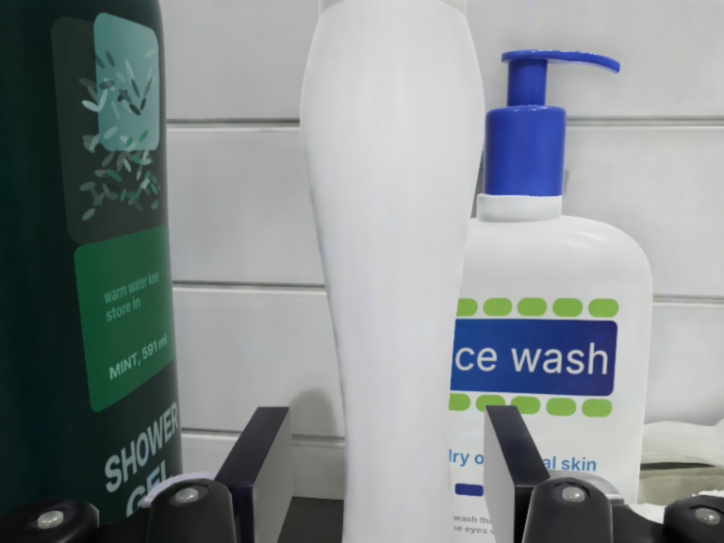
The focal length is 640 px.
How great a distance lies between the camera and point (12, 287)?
0.497 feet

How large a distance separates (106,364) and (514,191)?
0.469 feet

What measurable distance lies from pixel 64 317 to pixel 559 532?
0.127 meters

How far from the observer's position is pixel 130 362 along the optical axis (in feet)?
0.611

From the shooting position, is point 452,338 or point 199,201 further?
point 199,201

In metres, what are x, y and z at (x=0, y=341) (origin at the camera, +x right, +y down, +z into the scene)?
(-0.084, 0.016, 0.153)

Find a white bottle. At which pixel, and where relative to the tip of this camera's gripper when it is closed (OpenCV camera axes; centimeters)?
(366, 128), offset (-0.5, -6.5, -3.7)

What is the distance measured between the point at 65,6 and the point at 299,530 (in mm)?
227

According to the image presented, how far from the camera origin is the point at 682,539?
86 mm

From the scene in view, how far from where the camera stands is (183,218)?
0.299 metres

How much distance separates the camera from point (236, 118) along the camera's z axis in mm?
286

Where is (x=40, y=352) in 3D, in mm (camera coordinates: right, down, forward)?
(-77, 19, 157)

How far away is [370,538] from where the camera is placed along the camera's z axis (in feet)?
0.366

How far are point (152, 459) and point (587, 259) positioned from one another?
15.5cm

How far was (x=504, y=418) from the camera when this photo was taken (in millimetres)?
132

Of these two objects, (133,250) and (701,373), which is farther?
(701,373)

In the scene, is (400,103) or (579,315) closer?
(400,103)

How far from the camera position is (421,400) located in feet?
0.359
